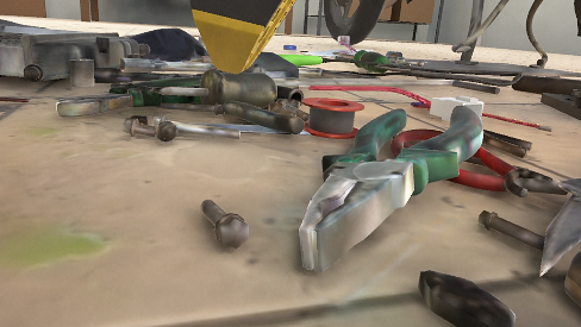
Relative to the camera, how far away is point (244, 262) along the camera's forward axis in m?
0.126

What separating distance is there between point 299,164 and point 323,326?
12.3cm

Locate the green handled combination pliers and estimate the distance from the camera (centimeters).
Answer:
[344,190], 14.3 centimeters

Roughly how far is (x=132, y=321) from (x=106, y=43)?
0.390 meters

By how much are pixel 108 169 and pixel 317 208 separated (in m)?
0.110

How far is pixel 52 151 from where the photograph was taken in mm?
213

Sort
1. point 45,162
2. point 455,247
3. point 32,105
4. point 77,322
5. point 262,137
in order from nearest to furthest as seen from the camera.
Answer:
1. point 77,322
2. point 455,247
3. point 45,162
4. point 262,137
5. point 32,105

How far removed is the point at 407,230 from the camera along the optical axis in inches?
6.04

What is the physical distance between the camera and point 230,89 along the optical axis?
0.320 meters

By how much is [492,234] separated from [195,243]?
10.3cm

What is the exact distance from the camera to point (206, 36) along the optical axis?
216mm

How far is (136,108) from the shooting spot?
1.058 ft

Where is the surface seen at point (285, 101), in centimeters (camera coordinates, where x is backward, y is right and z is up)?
(-33.5, -0.4, 4.8)

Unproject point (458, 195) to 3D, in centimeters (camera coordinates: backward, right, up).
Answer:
(-19.0, 7.4, -1.4)

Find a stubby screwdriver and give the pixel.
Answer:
(236,85)

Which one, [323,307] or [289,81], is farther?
[289,81]

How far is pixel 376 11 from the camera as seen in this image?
1575 millimetres

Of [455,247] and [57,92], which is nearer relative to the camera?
[455,247]

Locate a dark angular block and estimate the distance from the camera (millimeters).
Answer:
[462,295], 105 millimeters

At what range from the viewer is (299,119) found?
26.0 cm
